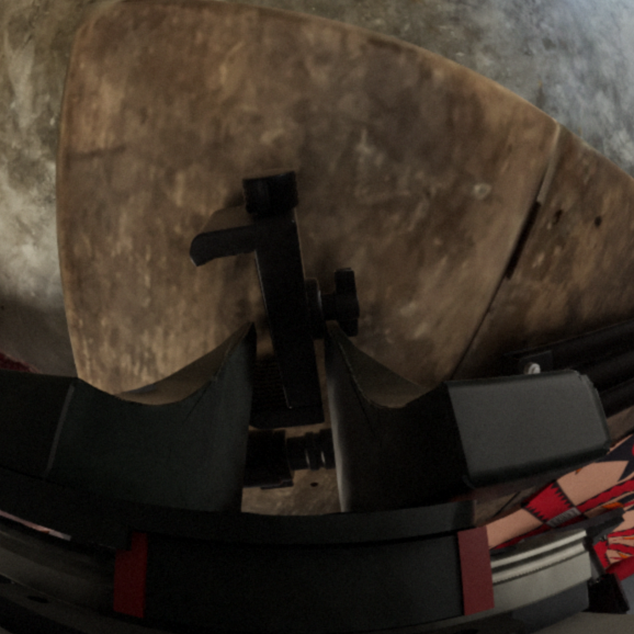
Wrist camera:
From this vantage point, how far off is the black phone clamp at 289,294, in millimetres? Depth: 109mm.
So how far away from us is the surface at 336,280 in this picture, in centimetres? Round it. Roughly 12cm from the viewpoint.
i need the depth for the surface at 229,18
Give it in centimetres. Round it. I'd estimate 9cm.
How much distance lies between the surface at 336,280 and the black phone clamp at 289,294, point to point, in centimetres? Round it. roughly 2cm
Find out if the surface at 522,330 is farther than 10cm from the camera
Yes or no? yes
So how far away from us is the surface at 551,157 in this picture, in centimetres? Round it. Looks like 12cm.
